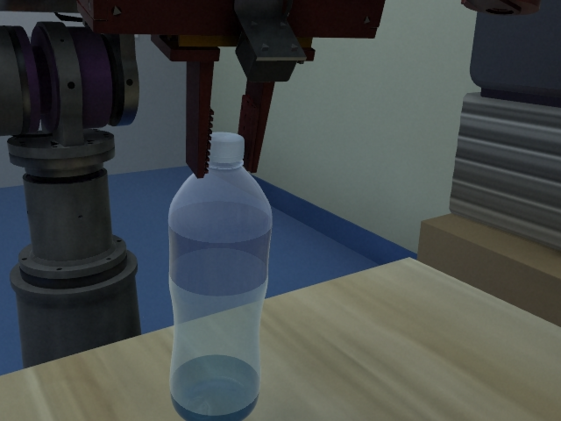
the spot at (67, 112) observed depth = 24.4 in
depth reading for the clear bottle seen at (229, 274) = 13.4 in
the spot at (249, 94) observed depth = 13.3 in
the spot at (48, 46) camera distance = 23.7 in
farthest of the spot at (84, 132) and the spot at (301, 3) = The spot at (84, 132)
camera range to the spot at (104, 65) = 24.8 in
real distance the clear bottle seen at (229, 274) to the spot at (249, 94) = 4.4 in
